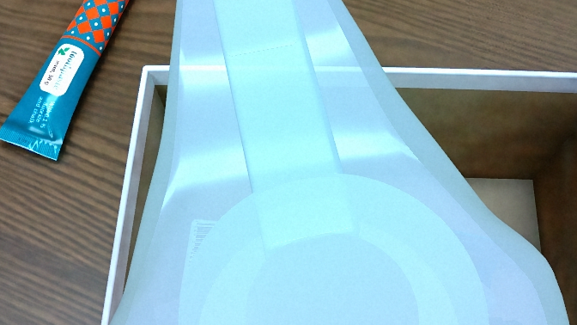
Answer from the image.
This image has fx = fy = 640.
camera to pixel (7,174) distance pls
1. 13.5 cm
2. 34.9 cm
3. 21.7 cm
2. 34.9 cm
In this picture, how far from the camera is pixel (513,169)?
1. 15.8 cm
2. 32.4 cm
3. 66.7 cm
4. 137.3 cm
2. 32.4 cm
Determine the distance from pixel (27,123) to pixel (47,313).
1. 2.8 cm
2. 5.4 cm
3. 10.2 cm
3. 10.2 cm
Which is more close to camera, pixel (47,313) or pixel (1,61)?
1. pixel (1,61)
2. pixel (47,313)
2. pixel (47,313)
Please report the distance between the lens and pixel (50,265).
1. 32.8 cm
2. 18.6 cm
1. 32.8 cm
How far off is pixel (1,61) from pixel (566,211)?
1. 31.8 cm
2. 22.6 cm
1. 31.8 cm
